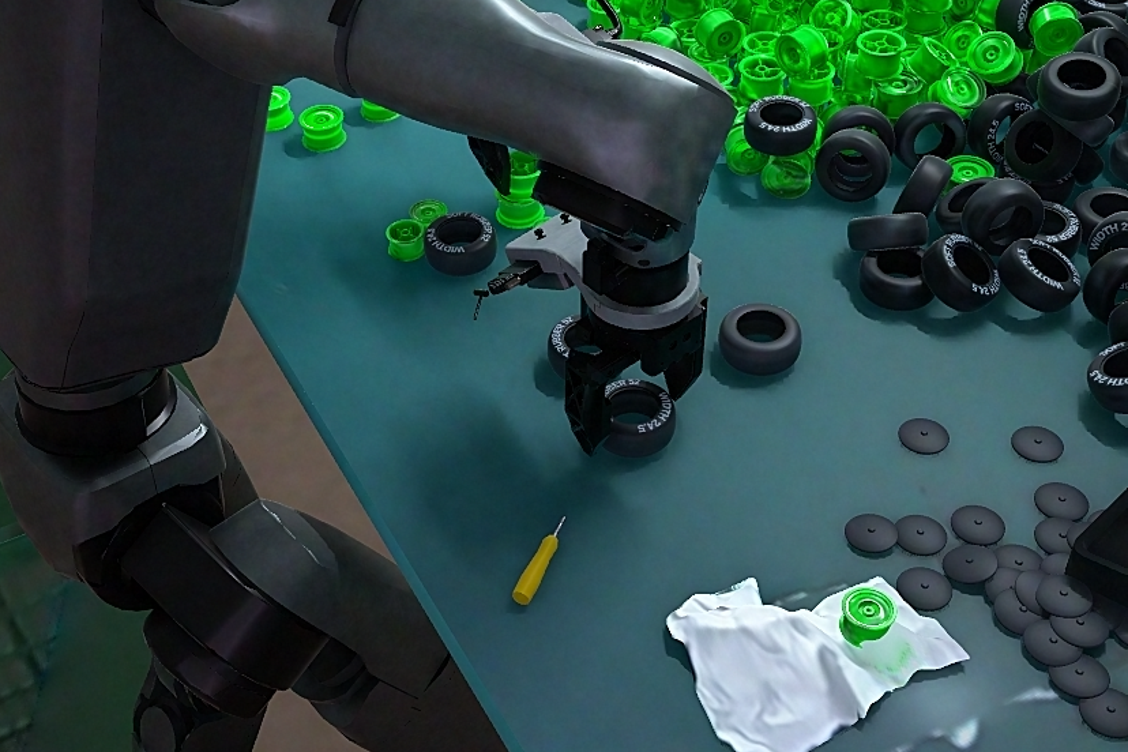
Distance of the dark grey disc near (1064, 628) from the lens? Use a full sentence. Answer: The camera sees the dark grey disc near (1064, 628) at a depth of 77.4 cm.
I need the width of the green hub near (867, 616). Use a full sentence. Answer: The real width of the green hub near (867, 616) is roughly 2.5 cm.
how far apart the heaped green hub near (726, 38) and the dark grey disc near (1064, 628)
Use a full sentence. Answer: Taking depth into account, the heaped green hub near (726, 38) and the dark grey disc near (1064, 628) are 54.1 cm apart.
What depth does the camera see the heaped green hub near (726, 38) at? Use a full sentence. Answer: In camera coordinates, the heaped green hub near (726, 38) has a depth of 117.4 cm.
